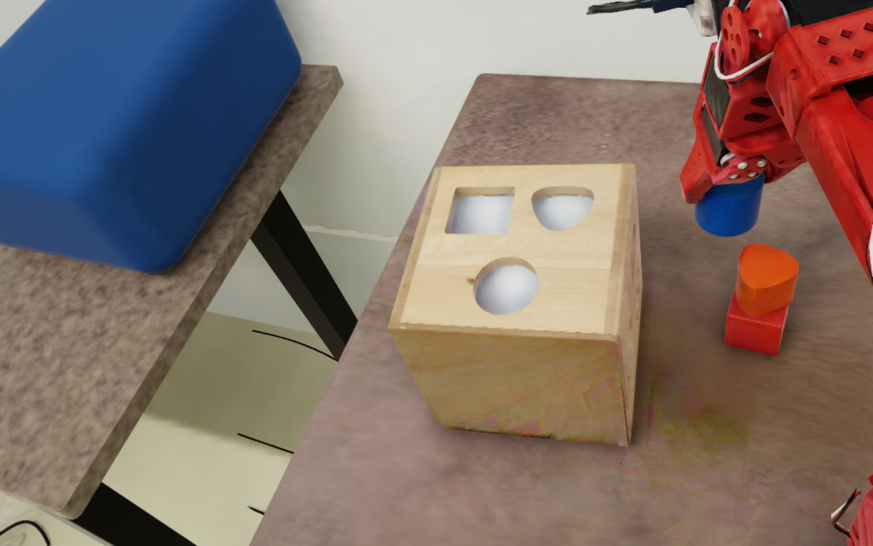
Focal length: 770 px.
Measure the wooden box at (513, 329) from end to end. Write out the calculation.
Physical size ~ 19.1 cm
Opposite edges: (505, 434), (526, 165)
Apparent size = sqrt((526 - 505)**2 + (434 - 165)**2) = 270 px
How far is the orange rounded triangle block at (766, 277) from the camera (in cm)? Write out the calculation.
Physical size ~ 4.8 cm
Opposite edges: (763, 316), (770, 246)
Apparent size = sqrt((770 - 763)**2 + (316 - 246)**2) = 70 px
Distance = focal length * physical size / apparent size = 770 * 4.8 / 70 = 52.8 cm
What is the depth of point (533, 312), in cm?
44.9
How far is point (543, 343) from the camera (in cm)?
44.3
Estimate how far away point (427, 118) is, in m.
0.938
